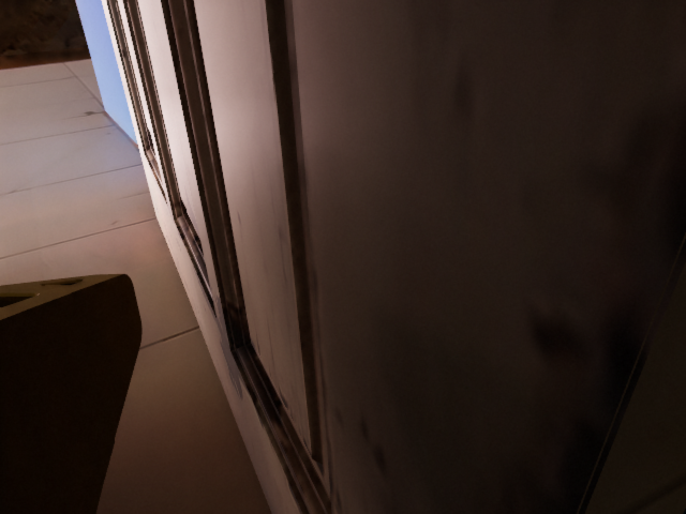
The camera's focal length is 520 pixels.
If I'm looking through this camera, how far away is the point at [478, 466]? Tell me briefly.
8.7 cm from the camera.

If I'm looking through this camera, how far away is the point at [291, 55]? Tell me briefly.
14.8 cm from the camera.

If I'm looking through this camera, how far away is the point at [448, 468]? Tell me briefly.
9.8 cm from the camera.

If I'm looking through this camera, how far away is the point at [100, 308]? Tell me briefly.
8.3 cm from the camera.

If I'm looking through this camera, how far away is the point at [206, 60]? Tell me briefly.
23.3 cm from the camera.

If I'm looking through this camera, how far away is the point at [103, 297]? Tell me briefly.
8.4 cm from the camera.

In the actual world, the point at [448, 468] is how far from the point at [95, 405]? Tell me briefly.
Approximately 6.3 cm.

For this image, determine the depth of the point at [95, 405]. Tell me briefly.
Roughly 8.1 cm.

